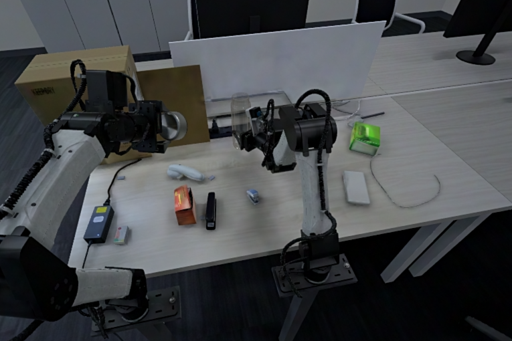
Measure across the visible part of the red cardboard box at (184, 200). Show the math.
Actual span ~ 12.4 cm
Opposite edges: (184, 185), (186, 224)
Span in the image = sqrt((186 - 184)**2 + (224 - 185)**2) = 39 px
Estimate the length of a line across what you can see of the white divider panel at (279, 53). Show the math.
Actual span ~ 21.4 cm
Opposite edges: (277, 31), (283, 90)
Span in the image = sqrt((283 - 277)**2 + (90 - 31)**2) = 59 px
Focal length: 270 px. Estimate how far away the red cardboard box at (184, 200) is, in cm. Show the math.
Depth = focal length * actual span / span in the image = 270 * 12.4 / 39 = 85.8 cm
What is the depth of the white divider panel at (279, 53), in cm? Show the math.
Depth = focal length * actual span / span in the image = 270 * 21.4 / 59 = 97.9 cm
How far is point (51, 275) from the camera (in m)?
0.317
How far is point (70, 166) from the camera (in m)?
0.367
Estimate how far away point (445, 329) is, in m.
1.291
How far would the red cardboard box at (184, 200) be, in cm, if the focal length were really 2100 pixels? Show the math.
Depth = focal length * actual span / span in the image = 2100 * 12.4 / 39 = 667.7 cm
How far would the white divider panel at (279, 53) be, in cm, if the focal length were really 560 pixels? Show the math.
Depth = focal length * actual span / span in the image = 560 * 21.4 / 59 = 203.1 cm
